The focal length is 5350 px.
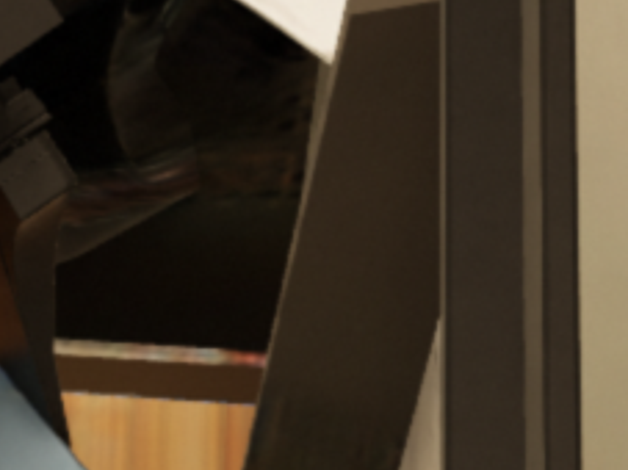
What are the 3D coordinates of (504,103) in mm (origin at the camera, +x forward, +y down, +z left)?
(1326, -33, -47)

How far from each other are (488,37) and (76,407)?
383mm

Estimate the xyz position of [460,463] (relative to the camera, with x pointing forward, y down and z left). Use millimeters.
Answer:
(1275, 54, -35)

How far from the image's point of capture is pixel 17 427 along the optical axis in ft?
5.097

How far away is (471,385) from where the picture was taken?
1.285m

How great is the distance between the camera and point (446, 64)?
1.330m

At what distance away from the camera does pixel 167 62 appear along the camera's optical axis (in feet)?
5.942

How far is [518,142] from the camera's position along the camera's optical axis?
1.321 meters

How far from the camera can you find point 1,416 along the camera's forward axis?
1.555 meters

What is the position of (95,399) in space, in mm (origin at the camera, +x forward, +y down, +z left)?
(1686, 52, 69)

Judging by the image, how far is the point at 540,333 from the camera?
4.139ft

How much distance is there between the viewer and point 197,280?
1.946 metres

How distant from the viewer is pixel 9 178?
147.0 cm
